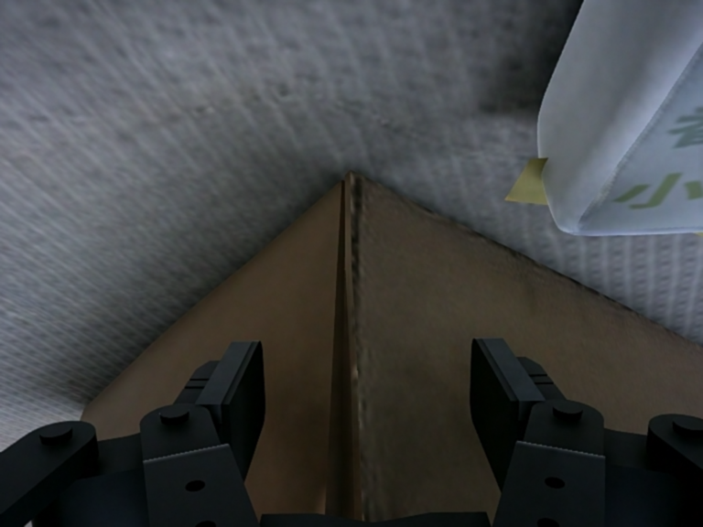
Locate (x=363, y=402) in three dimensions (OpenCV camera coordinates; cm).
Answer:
(0.3, 3.2, 14.1)

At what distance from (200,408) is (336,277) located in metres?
0.060

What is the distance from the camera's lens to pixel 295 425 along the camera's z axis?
15.1 cm

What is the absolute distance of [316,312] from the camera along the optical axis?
164 mm

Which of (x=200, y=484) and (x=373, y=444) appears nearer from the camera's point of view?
(x=200, y=484)

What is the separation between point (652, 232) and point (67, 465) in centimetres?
11.8

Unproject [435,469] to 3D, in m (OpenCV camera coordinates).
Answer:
(0.020, 0.049, 0.145)

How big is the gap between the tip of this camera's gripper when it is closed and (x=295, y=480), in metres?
0.028

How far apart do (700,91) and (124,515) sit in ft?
0.370

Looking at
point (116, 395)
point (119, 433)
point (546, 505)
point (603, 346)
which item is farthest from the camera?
point (116, 395)

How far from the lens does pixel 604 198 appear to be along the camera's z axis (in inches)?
4.56

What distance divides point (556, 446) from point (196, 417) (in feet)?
0.200

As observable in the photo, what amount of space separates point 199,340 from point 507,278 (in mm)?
113

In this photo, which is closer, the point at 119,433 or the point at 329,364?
the point at 329,364

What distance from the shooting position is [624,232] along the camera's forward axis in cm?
12.8

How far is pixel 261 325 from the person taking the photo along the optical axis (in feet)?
0.620

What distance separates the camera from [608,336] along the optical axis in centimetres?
22.6

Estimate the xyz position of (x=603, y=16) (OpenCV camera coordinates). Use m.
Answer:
(0.046, -0.045, 0.112)

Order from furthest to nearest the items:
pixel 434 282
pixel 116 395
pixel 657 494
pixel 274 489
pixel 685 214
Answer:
pixel 116 395
pixel 434 282
pixel 274 489
pixel 685 214
pixel 657 494

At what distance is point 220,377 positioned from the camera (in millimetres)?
128

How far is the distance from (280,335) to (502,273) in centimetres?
7.7

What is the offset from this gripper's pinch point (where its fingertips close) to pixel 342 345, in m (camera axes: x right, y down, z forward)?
(-0.006, -0.008, 0.004)

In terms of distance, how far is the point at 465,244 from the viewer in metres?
0.197

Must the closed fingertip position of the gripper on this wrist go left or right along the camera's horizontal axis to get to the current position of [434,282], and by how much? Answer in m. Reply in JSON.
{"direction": "right", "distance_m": 0.020}

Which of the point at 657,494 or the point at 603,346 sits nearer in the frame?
the point at 657,494

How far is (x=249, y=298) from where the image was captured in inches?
8.07

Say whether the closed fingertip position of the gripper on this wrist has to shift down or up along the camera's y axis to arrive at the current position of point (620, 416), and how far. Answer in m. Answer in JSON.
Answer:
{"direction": "down", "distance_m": 0.023}
